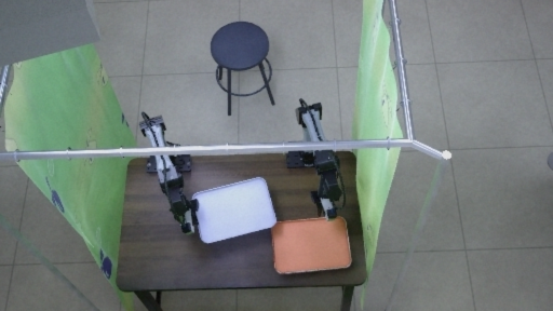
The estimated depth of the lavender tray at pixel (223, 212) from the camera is 2.70 metres.
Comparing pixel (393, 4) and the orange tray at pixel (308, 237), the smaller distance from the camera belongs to pixel (393, 4).
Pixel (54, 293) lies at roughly 3.49 metres from the camera.
